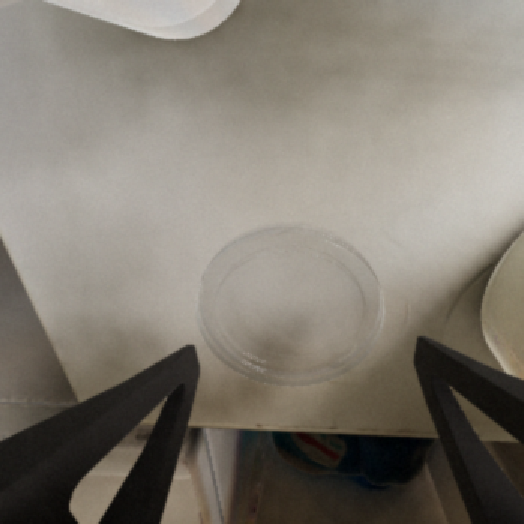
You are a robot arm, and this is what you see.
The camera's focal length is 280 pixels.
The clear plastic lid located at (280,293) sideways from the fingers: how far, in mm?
14 mm to the left
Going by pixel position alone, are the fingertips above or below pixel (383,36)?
below
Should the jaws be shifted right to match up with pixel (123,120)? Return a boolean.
false
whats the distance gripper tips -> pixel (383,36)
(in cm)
14.5 cm
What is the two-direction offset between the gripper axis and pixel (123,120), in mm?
93 mm to the left, 88 mm up
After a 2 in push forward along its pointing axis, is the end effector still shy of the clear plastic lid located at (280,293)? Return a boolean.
true
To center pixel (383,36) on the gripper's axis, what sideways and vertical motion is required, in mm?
36 mm to the right, 122 mm up
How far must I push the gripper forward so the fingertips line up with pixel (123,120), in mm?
75 mm
